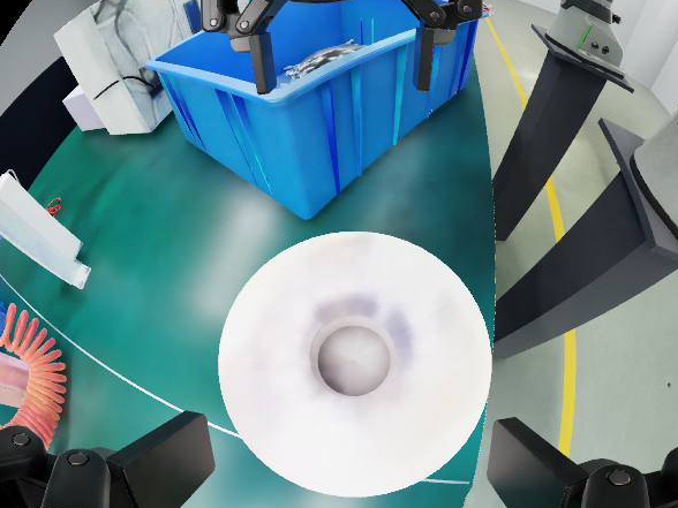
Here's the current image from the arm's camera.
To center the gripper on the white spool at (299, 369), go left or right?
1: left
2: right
1: left

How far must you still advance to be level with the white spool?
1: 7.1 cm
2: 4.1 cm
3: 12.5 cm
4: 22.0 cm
1: 7.1 cm

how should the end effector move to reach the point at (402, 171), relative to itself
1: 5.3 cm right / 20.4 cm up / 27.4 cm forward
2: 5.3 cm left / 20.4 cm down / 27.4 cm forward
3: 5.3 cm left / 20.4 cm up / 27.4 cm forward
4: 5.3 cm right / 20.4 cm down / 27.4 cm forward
1: 5.3 cm right / 20.4 cm up / 27.4 cm forward

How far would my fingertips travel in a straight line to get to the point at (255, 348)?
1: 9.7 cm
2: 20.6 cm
1: 9.7 cm

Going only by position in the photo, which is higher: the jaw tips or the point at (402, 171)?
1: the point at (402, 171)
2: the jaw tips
1: the point at (402, 171)

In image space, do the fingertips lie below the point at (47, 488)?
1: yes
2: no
2: no

